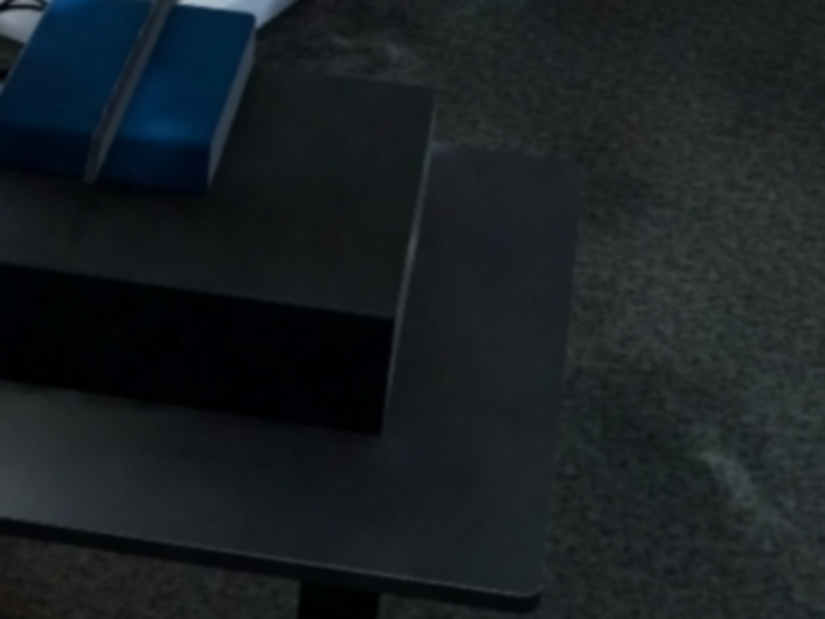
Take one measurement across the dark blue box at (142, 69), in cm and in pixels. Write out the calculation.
True size ≈ 18.2 cm
Edges: (22, 50), (244, 86)
Size in the image = sqrt((244 - 22)^2 + (86 - 50)^2) = 225 px
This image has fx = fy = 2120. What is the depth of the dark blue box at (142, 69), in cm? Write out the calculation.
Distance = focal length * true size / size in the image = 2120 * 18.2 / 225 = 171.5 cm
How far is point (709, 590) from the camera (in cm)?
255.4
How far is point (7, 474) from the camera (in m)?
1.528
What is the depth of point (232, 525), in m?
1.496
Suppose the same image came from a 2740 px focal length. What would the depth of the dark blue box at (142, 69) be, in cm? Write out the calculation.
Distance = focal length * true size / size in the image = 2740 * 18.2 / 225 = 221.6 cm
